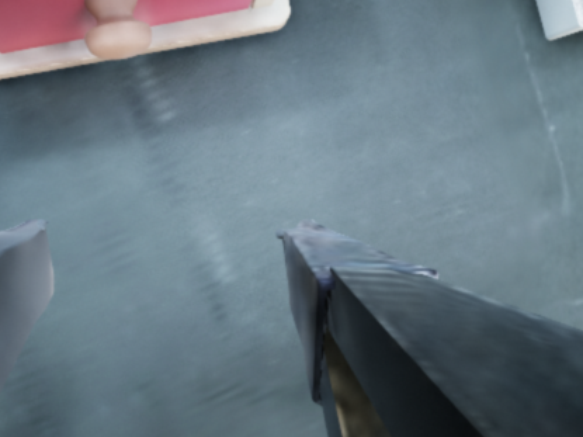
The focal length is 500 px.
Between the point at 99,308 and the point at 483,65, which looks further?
the point at 483,65

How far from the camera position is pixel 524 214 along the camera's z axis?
273 millimetres

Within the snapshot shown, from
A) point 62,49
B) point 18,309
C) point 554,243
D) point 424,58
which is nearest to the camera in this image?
point 18,309

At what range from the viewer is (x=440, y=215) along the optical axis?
0.867 ft

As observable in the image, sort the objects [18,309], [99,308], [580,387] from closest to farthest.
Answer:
[580,387] < [18,309] < [99,308]

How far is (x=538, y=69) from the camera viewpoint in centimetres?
26.8

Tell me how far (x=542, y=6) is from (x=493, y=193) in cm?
9.5

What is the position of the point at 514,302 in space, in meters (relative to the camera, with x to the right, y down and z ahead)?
(0.114, 0.043, 0.276)

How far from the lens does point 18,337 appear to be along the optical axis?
8.0 cm

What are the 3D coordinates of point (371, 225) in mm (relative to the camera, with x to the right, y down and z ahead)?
(39, 3, 258)

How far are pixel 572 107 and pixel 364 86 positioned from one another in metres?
0.11

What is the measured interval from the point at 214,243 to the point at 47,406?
114mm

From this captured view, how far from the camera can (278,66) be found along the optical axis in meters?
0.24

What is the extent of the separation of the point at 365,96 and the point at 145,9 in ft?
0.37

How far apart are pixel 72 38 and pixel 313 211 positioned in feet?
0.45

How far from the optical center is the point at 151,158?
0.766 feet

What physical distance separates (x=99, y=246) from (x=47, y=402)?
81mm

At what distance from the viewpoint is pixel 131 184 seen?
0.763 feet

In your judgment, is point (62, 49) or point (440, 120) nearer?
point (62, 49)

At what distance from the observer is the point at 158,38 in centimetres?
21.9

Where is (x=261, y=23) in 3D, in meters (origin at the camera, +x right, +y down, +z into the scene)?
(-0.014, -0.090, 0.228)

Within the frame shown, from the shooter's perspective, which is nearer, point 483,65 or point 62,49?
point 62,49

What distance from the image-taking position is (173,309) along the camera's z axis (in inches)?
9.50
